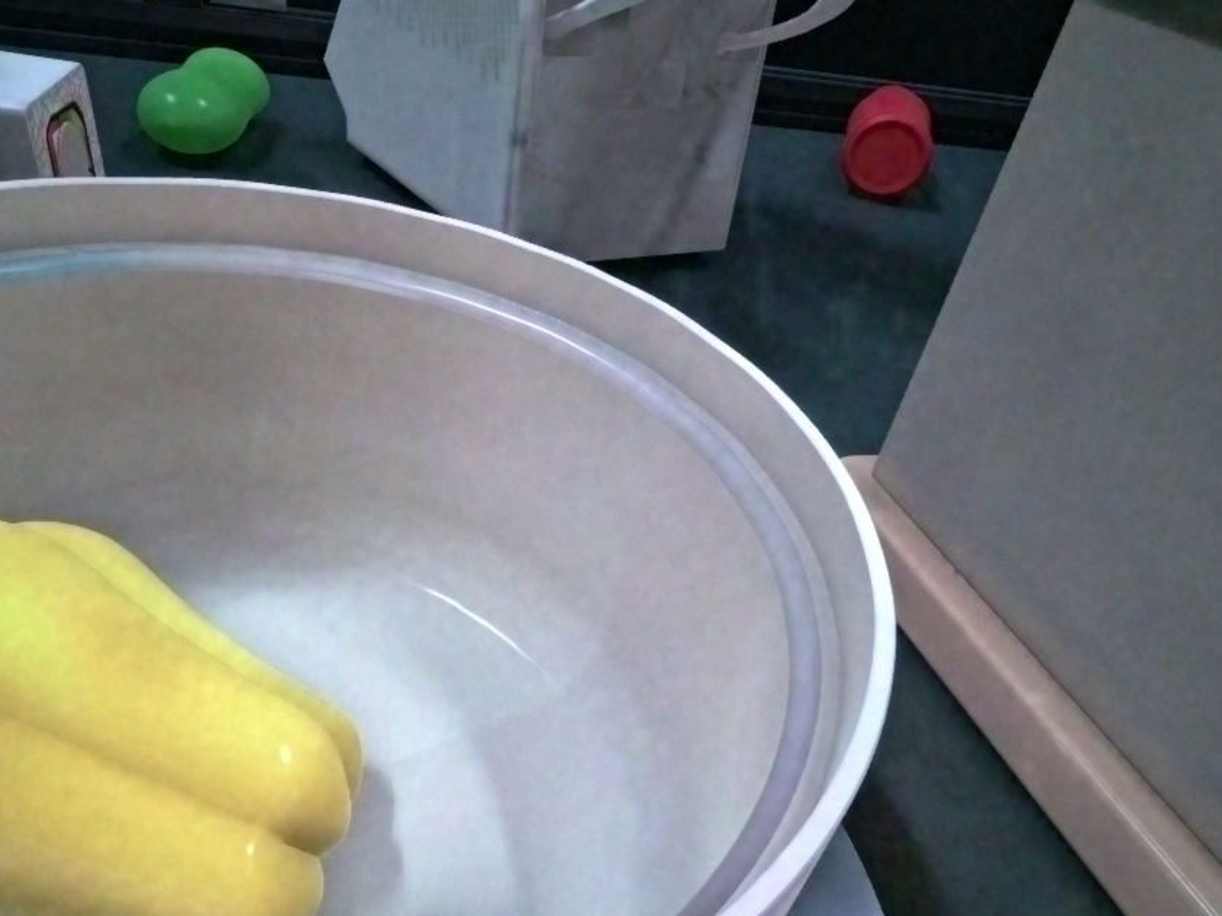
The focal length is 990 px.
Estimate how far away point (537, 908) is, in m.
0.115
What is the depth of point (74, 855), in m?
0.095
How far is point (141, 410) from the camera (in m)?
0.136
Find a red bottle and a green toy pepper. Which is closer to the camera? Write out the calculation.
Red bottle: at (900, 150), depth: about 34.3 cm
Green toy pepper: at (206, 116), depth: about 27.3 cm
Comparison: 27.3 < 34.3
Closer: green toy pepper
